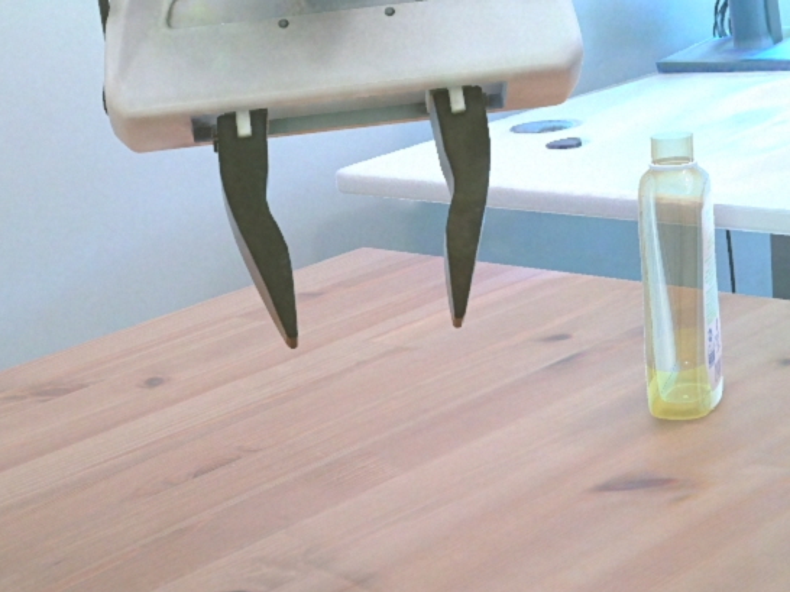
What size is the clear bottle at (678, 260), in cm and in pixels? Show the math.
Physical size ≈ 14.8 cm
Opposite edges: (672, 131), (686, 419)
Apparent size = √((686 - 672)² + (419 - 131)²) = 288 px
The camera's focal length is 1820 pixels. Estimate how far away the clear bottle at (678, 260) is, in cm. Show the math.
Distance = focal length × physical size / apparent size = 1820 × 14.8 / 288 = 93.5 cm
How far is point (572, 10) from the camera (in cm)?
76.2
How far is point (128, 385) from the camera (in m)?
1.115
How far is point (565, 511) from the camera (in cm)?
84.7
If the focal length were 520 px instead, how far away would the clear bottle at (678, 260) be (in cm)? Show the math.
Distance = focal length × physical size / apparent size = 520 × 14.8 / 288 = 26.7 cm
